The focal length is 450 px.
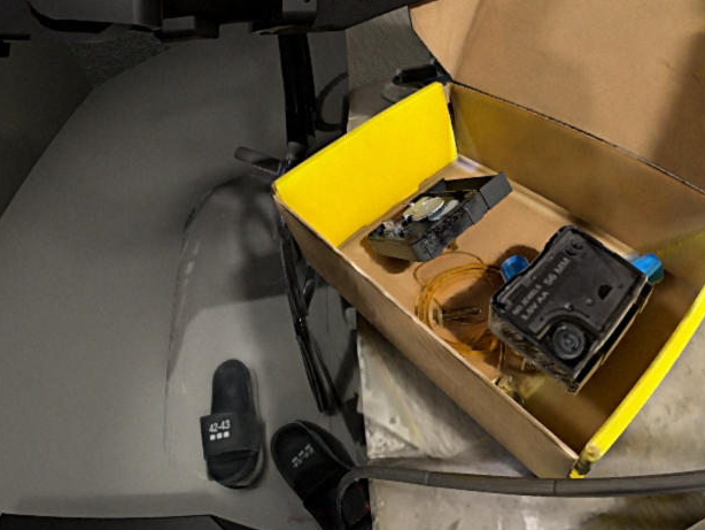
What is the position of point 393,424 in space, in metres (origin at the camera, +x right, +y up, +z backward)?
(0.017, -0.067, -0.179)

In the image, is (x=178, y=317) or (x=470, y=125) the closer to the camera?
(x=470, y=125)

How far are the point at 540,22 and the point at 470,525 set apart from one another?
0.229m

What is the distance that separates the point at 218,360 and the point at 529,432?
0.905 metres

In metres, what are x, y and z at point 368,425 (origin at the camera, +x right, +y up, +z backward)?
(0.006, -0.068, -0.182)

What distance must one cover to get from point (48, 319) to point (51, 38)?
57.34 inches

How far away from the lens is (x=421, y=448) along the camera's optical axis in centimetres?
16.9

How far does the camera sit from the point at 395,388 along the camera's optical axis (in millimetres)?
190

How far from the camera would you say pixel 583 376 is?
134 millimetres

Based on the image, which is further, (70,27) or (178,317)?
(178,317)

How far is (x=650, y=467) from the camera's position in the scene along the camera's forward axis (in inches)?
5.21

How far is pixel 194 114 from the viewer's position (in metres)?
1.887

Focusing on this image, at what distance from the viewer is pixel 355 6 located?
178 mm

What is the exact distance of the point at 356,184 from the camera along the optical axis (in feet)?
0.779

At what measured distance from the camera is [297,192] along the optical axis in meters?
0.220

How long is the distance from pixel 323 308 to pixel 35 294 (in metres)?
1.201

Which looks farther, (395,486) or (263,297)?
(263,297)
